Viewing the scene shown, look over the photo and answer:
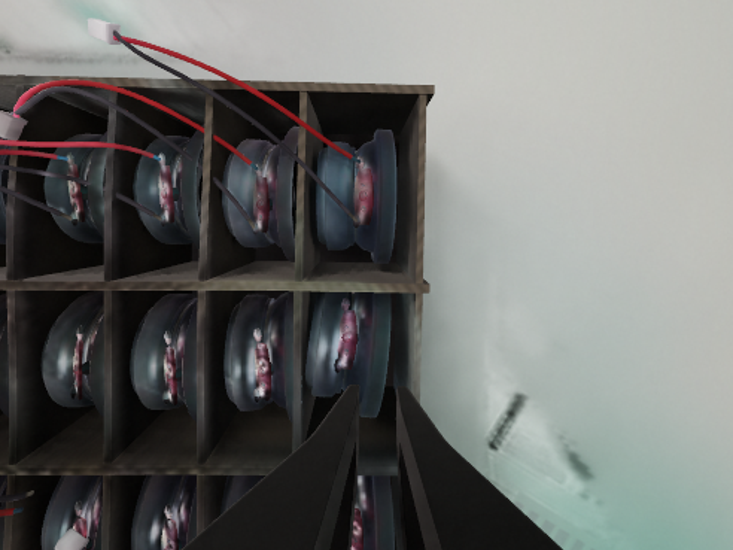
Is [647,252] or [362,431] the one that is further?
[647,252]

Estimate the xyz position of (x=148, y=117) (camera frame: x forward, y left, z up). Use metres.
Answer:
(0.122, 0.083, 0.062)

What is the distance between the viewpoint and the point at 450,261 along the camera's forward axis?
0.176 m

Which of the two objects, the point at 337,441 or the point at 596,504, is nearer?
the point at 337,441

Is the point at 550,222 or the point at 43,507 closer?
the point at 43,507

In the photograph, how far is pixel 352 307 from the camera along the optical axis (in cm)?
13.6

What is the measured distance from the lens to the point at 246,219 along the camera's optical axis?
11.8cm

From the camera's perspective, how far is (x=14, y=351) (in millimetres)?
117

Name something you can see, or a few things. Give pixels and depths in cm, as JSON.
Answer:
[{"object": "loudspeaker", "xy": [79, 218], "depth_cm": 11.5}]

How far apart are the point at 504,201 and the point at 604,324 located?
0.080 m

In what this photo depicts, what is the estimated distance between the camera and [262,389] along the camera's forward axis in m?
0.128

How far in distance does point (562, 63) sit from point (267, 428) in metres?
0.216

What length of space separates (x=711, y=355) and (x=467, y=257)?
13.5 cm

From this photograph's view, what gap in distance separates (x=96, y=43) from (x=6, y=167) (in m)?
0.098

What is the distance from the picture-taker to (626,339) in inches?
7.31

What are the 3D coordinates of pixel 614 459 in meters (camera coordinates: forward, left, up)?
(0.196, -0.125, -0.088)

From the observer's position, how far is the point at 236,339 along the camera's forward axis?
0.417 feet

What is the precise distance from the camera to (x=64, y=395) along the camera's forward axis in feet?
0.424
